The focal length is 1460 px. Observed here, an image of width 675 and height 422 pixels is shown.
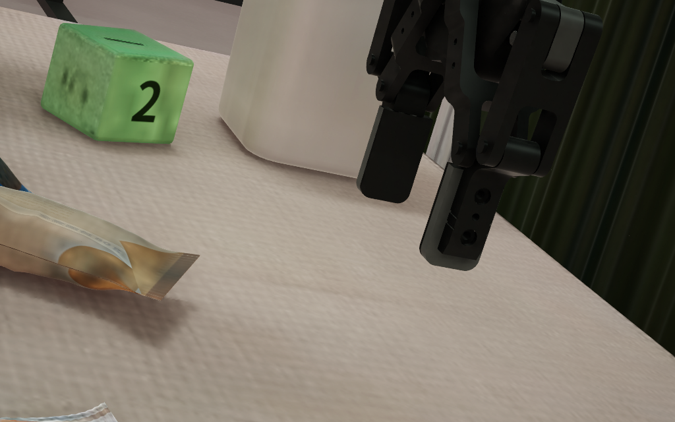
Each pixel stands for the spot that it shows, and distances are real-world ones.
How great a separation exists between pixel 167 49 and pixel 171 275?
350 mm

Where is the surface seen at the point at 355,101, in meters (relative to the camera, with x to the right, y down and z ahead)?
(0.014, -0.082, 1.098)

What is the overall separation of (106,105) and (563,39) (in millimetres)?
575

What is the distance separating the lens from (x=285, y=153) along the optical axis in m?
1.097

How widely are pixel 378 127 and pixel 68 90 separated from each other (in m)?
0.493

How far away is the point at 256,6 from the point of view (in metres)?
1.127

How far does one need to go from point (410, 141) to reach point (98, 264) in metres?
0.203

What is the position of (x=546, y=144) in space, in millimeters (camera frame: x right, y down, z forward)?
(72, -23, 501)

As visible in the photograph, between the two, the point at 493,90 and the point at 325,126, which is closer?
the point at 493,90

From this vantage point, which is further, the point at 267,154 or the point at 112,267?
the point at 267,154

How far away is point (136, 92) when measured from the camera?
3.355 ft

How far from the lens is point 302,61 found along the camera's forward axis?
1.074 m

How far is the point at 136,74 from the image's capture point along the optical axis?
1.017 m

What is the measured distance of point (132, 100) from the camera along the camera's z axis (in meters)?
1.023

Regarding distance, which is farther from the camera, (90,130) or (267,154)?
(267,154)

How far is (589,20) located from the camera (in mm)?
488

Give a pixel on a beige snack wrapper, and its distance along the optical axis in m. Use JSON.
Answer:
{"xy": [39, 250], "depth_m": 0.725}

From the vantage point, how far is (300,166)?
1.110m

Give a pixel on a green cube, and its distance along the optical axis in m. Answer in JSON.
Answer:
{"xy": [80, 90], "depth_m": 1.025}
